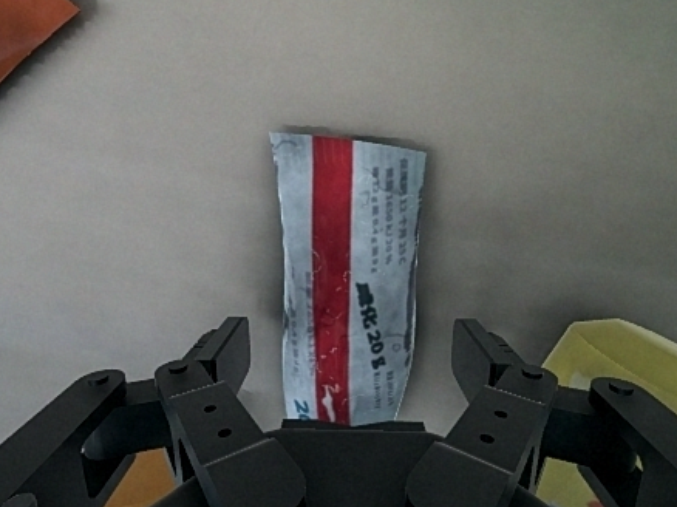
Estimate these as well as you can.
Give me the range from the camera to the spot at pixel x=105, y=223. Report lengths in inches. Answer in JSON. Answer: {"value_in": 6.3}
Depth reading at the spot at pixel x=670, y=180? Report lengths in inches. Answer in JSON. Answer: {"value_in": 5.9}
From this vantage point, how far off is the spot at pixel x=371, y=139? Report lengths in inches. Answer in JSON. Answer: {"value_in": 5.8}
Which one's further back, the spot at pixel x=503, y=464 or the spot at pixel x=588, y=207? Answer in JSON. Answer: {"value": "spot at pixel x=588, y=207"}
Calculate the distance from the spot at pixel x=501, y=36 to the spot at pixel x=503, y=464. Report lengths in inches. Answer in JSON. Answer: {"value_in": 5.3}
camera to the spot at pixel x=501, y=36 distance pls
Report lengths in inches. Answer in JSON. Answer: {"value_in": 5.4}
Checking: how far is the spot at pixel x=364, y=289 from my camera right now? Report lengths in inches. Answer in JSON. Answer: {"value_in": 5.8}
